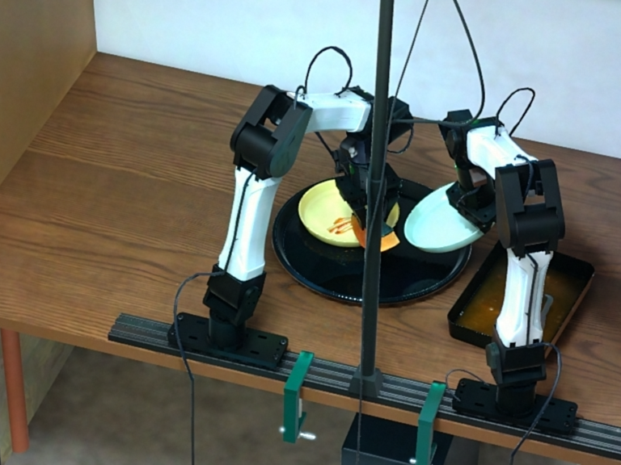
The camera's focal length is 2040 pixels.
Prompt: Say the depth of the spot at pixel (x=139, y=379).
Response: 4.50 m.

Prompt: Can you estimate how far the spot at pixel (x=139, y=379) is from the spot at pixel (x=356, y=307)?
Response: 1.04 m.

Prompt: distance camera the spot at pixel (x=150, y=436)
Response: 4.36 m.

Prompt: Along the viewing direction, how far away is the spot at pixel (x=8, y=52)?
Response: 3.74 m.

